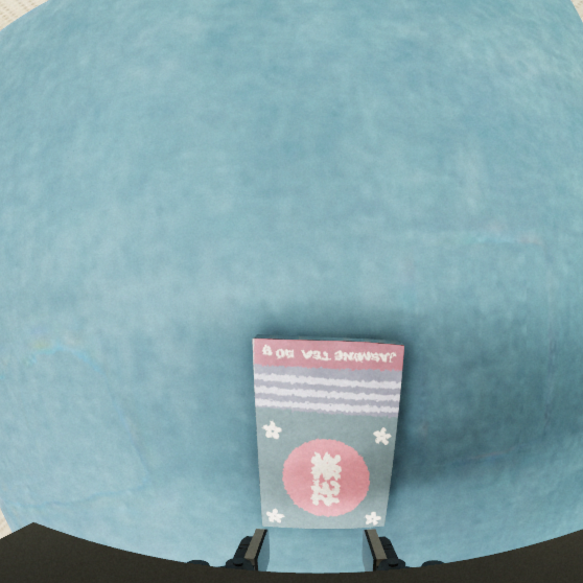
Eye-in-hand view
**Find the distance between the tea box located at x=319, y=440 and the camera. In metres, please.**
0.216

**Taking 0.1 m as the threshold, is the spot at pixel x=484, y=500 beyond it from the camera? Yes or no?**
Yes

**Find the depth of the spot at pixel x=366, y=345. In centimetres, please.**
21.2

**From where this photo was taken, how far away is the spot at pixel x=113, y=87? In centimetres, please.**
23.7

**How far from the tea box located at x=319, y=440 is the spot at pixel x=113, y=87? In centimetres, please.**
32.2

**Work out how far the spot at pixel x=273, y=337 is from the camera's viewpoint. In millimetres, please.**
220

